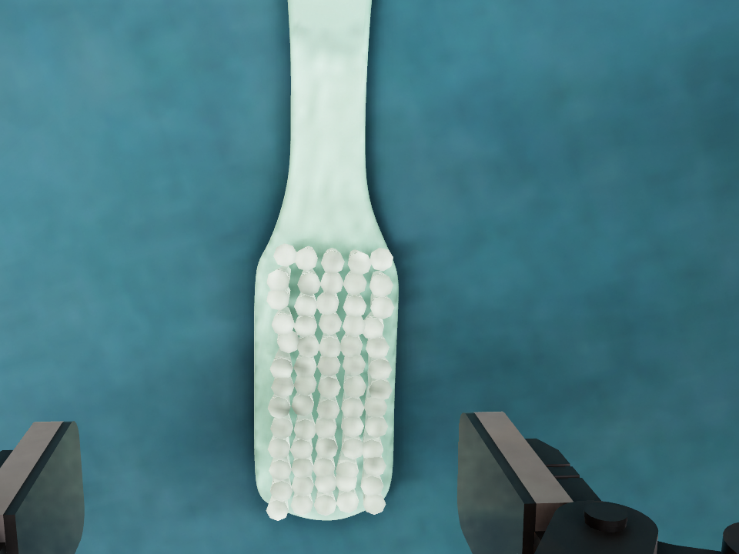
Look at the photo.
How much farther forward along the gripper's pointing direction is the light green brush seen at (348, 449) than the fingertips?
about 46 mm
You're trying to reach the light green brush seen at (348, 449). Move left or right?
right
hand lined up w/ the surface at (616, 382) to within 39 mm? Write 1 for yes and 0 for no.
0
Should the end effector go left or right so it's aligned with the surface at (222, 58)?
left
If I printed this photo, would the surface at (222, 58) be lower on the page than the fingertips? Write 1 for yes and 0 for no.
0
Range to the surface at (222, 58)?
about 205 mm
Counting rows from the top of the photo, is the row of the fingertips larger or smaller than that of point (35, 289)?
larger
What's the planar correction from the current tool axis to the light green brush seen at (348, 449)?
19 mm right, 16 mm down
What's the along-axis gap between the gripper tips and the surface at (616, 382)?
about 62 mm
